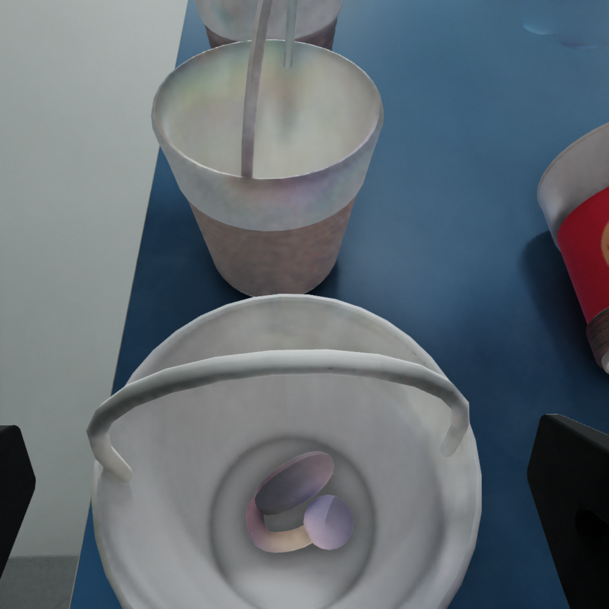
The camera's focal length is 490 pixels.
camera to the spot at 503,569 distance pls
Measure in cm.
15.2
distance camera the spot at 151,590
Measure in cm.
8.9
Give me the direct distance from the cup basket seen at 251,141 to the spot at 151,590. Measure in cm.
10.4
